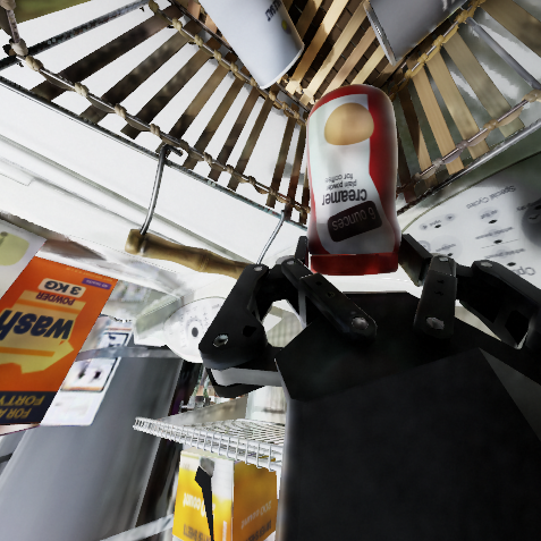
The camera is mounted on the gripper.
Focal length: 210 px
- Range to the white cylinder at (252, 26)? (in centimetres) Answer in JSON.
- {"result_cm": 11.1}
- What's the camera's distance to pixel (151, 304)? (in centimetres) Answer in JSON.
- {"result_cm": 74.1}
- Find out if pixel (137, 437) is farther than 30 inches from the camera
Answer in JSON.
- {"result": true}
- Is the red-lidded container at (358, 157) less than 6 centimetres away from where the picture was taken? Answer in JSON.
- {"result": false}
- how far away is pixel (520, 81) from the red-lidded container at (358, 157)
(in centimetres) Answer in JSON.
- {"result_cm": 18.5}
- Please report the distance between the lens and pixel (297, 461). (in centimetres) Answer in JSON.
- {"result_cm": 4.7}
